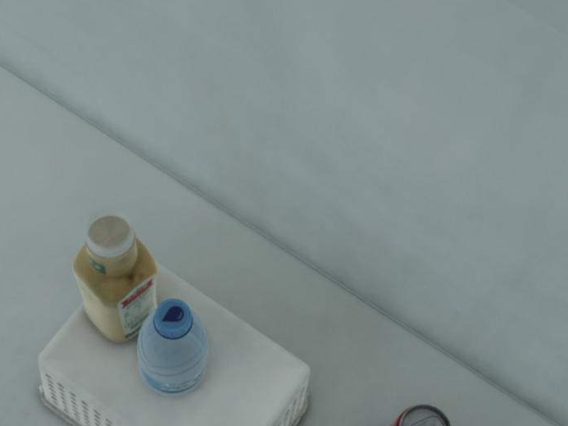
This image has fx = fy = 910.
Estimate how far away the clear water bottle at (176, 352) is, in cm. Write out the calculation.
Actual span ≈ 6.2 cm
Endpoints: (137, 351), (207, 353)
Span in pixels = √((207 - 137)² + (353 - 351)²) = 70 px
Distance = focal length · actual span / span in pixels = 910 · 6.2 / 70 = 80.6 cm
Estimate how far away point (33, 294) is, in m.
1.064
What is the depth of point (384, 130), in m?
0.791
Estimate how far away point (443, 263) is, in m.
0.917
